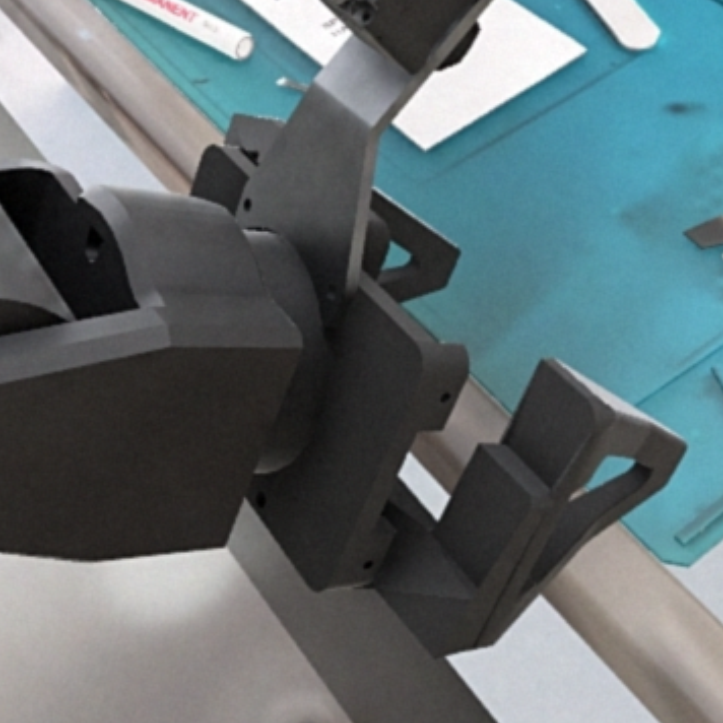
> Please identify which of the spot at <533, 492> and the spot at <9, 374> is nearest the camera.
spot at <9, 374>
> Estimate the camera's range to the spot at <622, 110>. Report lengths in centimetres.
48.1
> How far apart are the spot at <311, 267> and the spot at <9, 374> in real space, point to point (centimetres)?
8.0
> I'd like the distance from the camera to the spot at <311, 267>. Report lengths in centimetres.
25.4
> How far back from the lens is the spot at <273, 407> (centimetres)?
23.2
